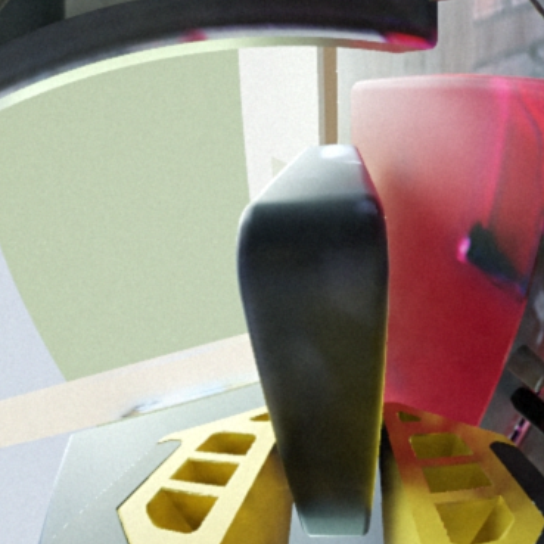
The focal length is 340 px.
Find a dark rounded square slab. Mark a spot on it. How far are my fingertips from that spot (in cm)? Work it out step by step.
Where the fingertips would meet: at (335, 415), depth ≈ 9.4 cm
Dark rounded square slab: at (328, 274), depth ≈ 4.3 cm
Forward = object depth − fingertip depth = 4.3 − 9.4 = -5.1 cm
Right of the fingertips ≈ -0.3 cm
Down from the fingertips ≈ -3.3 cm
Total distance = √(forward² + right² + down²) = √((-5.1)² + (-0.3)² + (-3.3)²) = 6.1 cm
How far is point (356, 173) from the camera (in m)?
0.061
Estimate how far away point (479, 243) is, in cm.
8.9
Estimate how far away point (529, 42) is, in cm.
8.0
